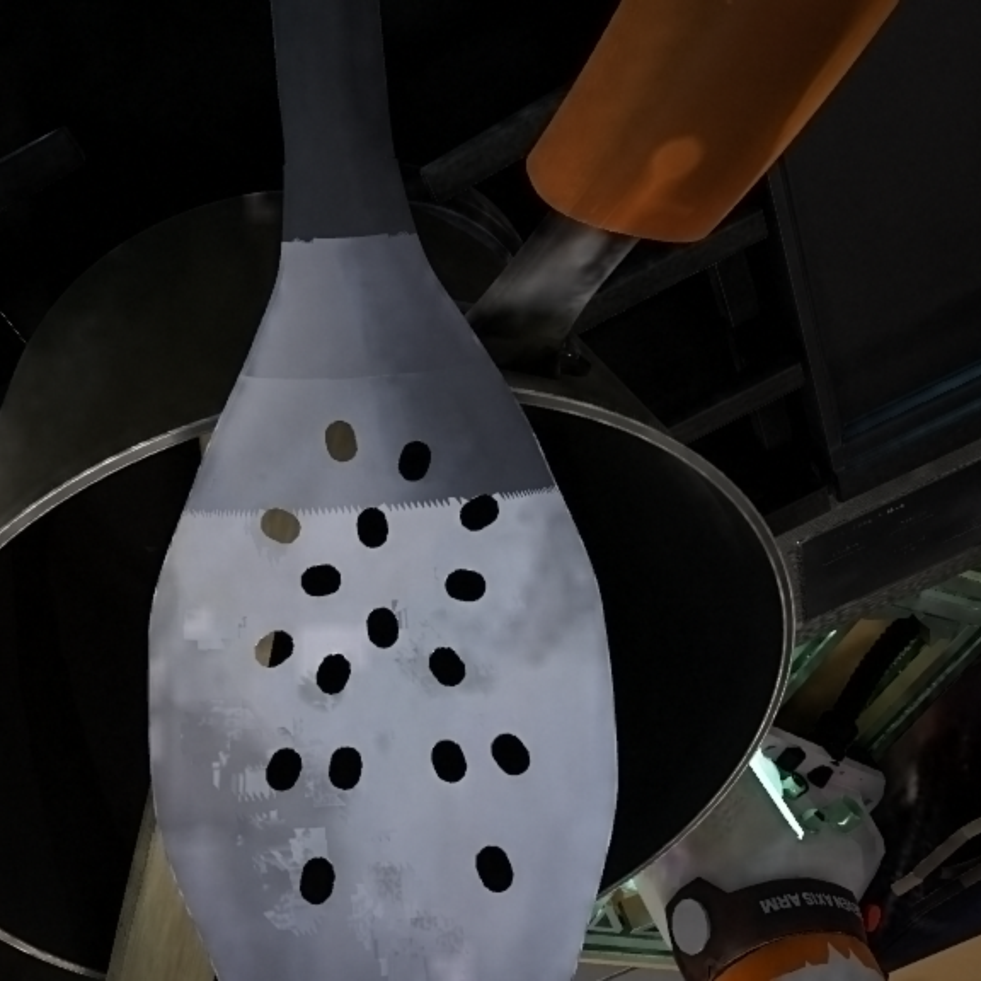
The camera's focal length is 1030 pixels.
Are my fingertips within 170 mm of pixel [668, 40]? (Y/N)
=> Y
how far is the hand from the dark-handled utensil at [384, 314] at the finger tips
=> 87 mm
Does reaching pixel [687, 155] mean moving the hand left or right?
=> Right
